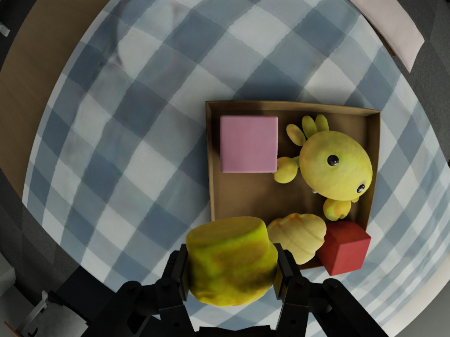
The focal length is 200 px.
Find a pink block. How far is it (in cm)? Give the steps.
Position in the image: (260, 139)
Endpoints: (220, 144), (277, 144)
Size in the image = 277 - 220 = 57 px
True size ≈ 4.8 cm
Distance = focal length × true size / size in the image = 200 × 4.8 / 57 = 16.8 cm
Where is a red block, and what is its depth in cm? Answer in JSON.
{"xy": [339, 245], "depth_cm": 18.5}
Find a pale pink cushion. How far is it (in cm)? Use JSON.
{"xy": [389, 19], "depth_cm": 52.4}
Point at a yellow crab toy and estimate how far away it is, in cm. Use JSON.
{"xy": [336, 153], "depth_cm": 16.1}
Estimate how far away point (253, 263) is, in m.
0.10
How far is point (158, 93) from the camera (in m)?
0.20
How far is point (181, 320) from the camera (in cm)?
6.4
